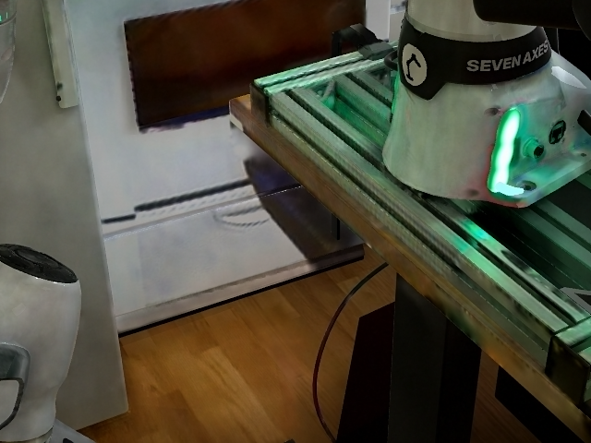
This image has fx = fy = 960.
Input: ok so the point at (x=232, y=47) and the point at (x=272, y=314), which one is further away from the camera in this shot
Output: point at (x=272, y=314)
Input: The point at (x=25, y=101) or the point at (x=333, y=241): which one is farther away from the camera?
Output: point at (x=333, y=241)
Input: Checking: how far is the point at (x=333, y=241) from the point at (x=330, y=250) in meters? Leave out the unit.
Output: 0.02
